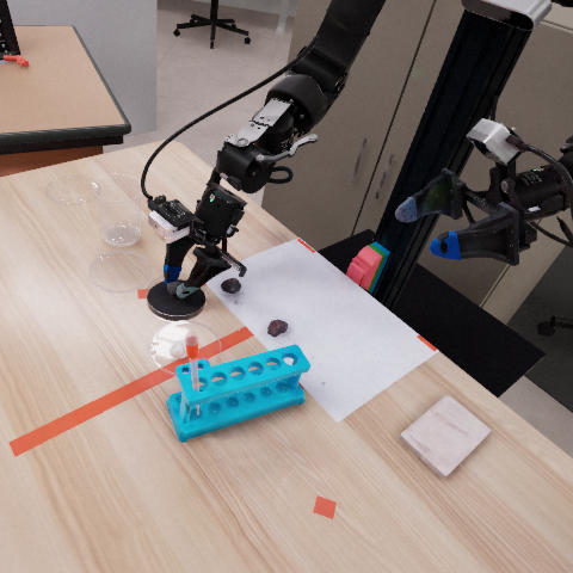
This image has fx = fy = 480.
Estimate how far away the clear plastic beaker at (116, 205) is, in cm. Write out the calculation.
Physical span ≈ 11.4 cm
Edge pixels: (116, 173), (116, 245)
Span in pixels = 245 − 173 = 72 px
Depth = focal length × physical span / span in pixels = 480 × 11.4 / 72 = 76.0 cm
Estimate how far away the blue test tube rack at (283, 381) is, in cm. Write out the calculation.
Physical span ≈ 17.2 cm
Edge pixels: (167, 408), (309, 362)
Span in pixels = √((309 − 167)² + (408 − 362)²) = 149 px
Depth = focal length × physical span / span in pixels = 480 × 17.2 / 149 = 55.4 cm
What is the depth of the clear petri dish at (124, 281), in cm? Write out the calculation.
Physical span ≈ 9.2 cm
Edge pixels: (89, 272), (151, 272)
Span in pixels = 151 − 89 = 62 px
Depth = focal length × physical span / span in pixels = 480 × 9.2 / 62 = 71.2 cm
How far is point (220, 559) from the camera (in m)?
0.45
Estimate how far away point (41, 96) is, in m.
1.10
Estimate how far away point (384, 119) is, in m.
1.32
